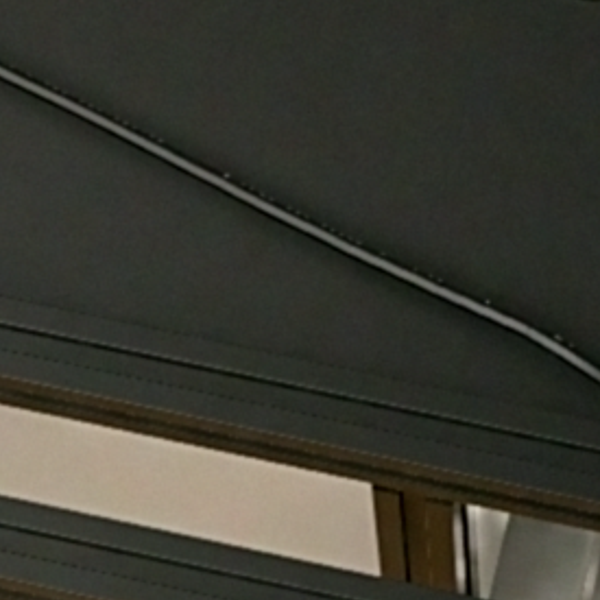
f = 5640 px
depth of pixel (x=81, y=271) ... 2.0 m
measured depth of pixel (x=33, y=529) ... 1.9 m
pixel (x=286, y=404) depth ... 2.0 m
